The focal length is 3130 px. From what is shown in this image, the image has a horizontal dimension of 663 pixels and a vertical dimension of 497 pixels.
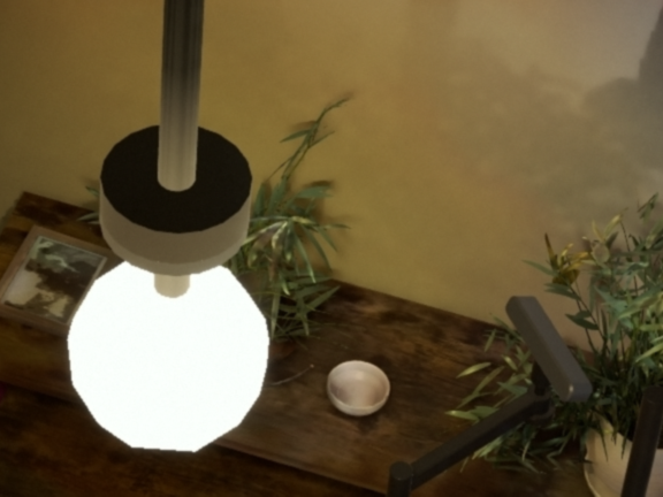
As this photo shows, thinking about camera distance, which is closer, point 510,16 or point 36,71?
point 510,16

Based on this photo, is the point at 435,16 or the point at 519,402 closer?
the point at 519,402

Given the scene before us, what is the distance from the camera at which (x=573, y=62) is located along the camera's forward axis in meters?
4.29

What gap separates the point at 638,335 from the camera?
4336 millimetres

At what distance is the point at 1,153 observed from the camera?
15.703ft

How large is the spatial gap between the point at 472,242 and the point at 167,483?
62.4 cm

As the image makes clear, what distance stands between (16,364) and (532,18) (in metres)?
0.93

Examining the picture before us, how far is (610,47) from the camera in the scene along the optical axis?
425.1 centimetres

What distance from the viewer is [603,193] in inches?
175.20

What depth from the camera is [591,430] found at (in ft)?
14.40

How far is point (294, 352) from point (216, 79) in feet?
1.38

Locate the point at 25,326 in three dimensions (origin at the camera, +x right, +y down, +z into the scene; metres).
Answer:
(-0.450, 0.114, 4.615)

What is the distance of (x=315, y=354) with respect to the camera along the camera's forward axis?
15.141ft

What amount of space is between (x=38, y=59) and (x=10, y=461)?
64.1 cm

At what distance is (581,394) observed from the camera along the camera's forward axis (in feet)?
12.82

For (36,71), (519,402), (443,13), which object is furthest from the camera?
(36,71)

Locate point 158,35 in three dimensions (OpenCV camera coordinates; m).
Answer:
(-0.249, -0.307, 4.502)
